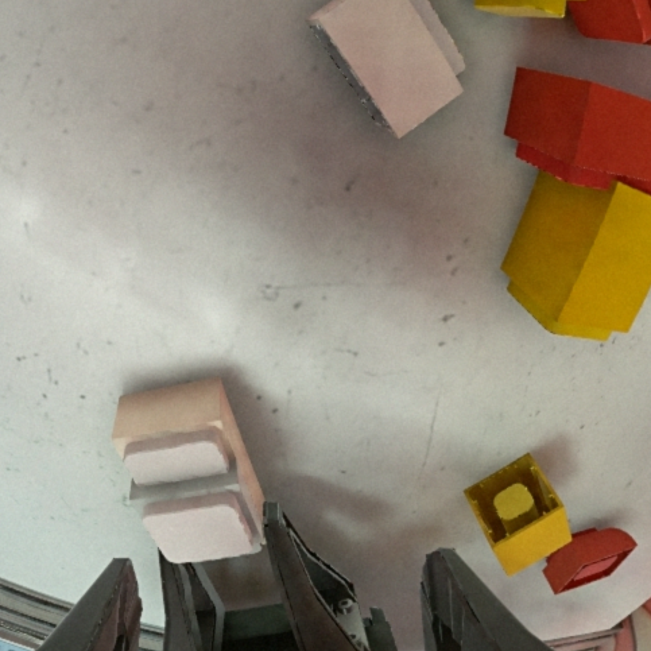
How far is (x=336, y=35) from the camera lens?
0.299ft

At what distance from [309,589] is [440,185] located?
0.441ft

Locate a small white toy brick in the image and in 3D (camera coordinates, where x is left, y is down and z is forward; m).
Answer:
(413, 82), at (-0.020, -0.051, 0.100)

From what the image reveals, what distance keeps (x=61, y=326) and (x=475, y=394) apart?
0.136m

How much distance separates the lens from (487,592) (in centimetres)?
8.5

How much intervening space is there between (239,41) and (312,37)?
17 millimetres

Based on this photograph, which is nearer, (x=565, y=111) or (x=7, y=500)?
(x=565, y=111)

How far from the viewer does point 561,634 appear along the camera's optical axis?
0.399 meters

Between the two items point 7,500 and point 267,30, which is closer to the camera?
point 267,30

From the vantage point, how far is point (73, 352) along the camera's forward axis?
136 millimetres

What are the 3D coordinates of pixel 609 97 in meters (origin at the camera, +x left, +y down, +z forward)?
(-0.065, -0.046, 0.094)

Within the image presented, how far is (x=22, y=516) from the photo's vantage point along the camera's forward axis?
0.173m

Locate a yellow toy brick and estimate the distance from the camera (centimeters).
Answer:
[523, 518], 19.1 centimeters

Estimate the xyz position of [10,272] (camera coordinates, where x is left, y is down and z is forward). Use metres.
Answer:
(0.084, -0.011, 0.119)

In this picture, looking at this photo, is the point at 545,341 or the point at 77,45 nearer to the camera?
the point at 77,45

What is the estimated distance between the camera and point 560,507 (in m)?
0.179

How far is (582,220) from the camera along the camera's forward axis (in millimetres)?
117

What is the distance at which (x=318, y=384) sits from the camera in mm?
158
